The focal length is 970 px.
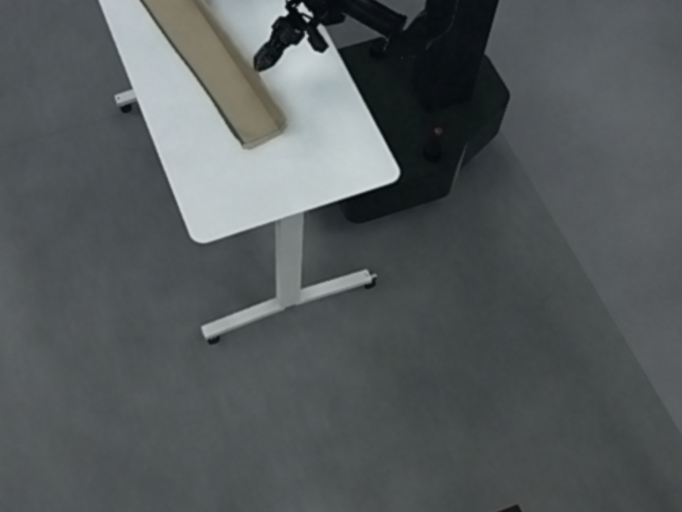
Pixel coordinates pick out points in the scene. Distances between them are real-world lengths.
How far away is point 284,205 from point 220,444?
0.915 m

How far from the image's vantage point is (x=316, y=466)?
3.069 metres

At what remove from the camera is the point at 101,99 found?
370.2cm

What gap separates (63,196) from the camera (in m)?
3.493

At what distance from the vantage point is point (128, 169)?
3560mm

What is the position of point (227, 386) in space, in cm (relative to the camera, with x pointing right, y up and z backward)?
(-37.3, -42.6, -318.1)

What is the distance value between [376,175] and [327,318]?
80.1cm

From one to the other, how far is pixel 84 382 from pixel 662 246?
2.070 metres

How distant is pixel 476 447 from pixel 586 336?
56.4 cm

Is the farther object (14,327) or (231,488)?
(14,327)

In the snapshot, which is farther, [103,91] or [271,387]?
[103,91]

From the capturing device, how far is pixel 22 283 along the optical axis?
10.901 ft

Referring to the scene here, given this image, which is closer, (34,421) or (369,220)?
(34,421)

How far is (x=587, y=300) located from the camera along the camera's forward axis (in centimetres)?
338.9

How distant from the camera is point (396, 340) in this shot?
3.286 m

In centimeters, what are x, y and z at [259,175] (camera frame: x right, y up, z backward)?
(-22.1, 21.7, -263.1)

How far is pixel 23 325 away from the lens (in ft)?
10.661
